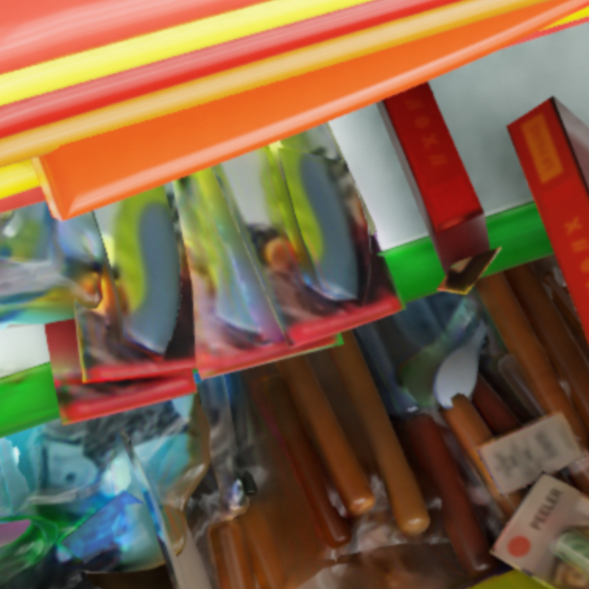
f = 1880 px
From the camera, how far is the peeler pack near 585,532? No need to be exact.
Around 1.3 meters
From this vantage point, how far off is pixel 89,558? No need to be exact.
Around 1.2 meters
Is it more than 2 meters from the camera to pixel 212,546?
No
